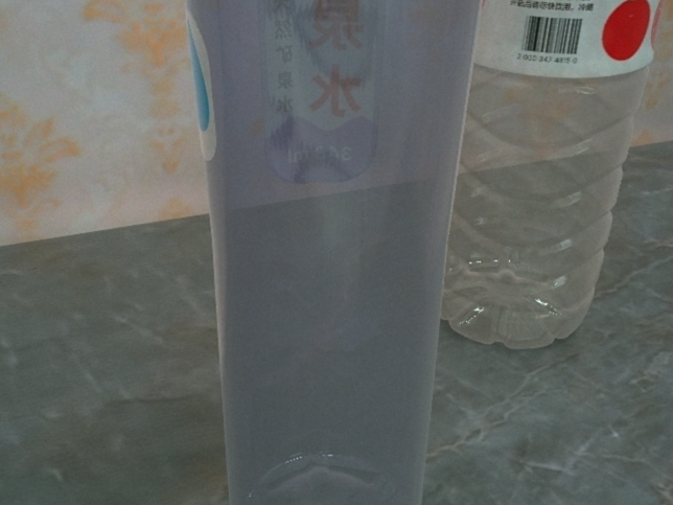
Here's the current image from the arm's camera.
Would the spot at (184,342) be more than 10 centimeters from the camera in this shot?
yes
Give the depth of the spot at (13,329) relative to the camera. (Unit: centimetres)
29.6 centimeters
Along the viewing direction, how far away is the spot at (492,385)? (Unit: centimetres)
27.5 centimeters
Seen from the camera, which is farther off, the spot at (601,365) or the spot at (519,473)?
the spot at (601,365)
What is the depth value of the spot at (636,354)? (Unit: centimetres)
29.1 centimeters
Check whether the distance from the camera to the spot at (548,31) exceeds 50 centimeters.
no
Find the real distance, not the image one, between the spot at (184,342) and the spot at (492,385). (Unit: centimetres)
11.6 centimeters
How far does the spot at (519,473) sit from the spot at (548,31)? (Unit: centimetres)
13.5 centimeters
